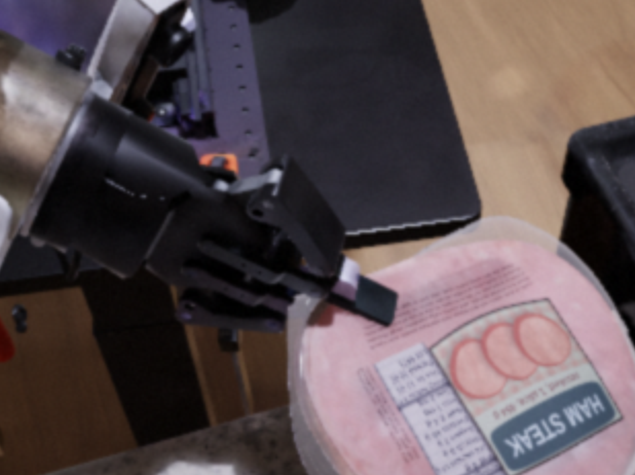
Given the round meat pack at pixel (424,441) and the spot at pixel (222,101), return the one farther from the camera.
spot at pixel (222,101)
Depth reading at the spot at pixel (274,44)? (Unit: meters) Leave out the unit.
0.959
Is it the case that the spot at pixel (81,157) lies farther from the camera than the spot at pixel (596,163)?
nope
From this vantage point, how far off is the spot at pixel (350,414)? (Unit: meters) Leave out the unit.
0.532
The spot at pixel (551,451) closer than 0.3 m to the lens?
nope
